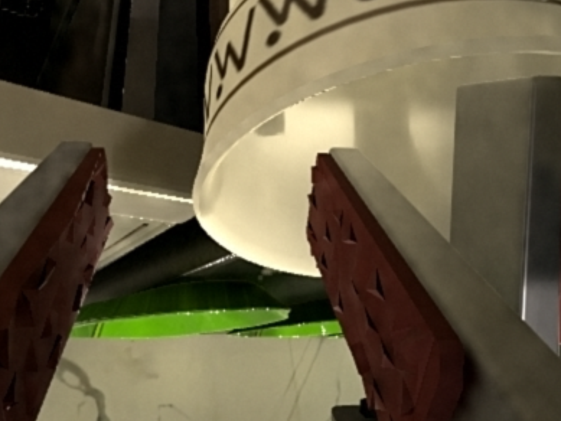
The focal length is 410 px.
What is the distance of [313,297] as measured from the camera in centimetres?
43.1

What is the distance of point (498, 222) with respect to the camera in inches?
2.91

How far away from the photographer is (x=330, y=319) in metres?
0.388

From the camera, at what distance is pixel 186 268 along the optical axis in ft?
0.918

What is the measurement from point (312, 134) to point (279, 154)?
1.2cm

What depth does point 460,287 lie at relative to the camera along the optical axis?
4.3 centimetres

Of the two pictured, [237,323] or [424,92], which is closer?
[424,92]

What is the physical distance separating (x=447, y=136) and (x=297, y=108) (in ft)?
0.116

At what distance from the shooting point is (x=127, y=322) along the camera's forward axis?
43.9cm

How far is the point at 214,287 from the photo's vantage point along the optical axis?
0.956ft

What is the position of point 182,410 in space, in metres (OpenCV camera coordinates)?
(-0.177, 0.327, 0.761)

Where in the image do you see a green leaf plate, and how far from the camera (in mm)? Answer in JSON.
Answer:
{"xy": [169, 309], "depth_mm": 274}

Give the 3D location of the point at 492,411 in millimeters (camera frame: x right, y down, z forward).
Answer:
(14, 13, 35)

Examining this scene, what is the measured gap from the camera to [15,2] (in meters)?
0.686

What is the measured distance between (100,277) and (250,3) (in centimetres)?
41.3

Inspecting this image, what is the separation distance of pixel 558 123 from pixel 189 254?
0.765ft

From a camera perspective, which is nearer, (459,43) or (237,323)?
(459,43)

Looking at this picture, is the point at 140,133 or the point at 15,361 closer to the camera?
the point at 15,361
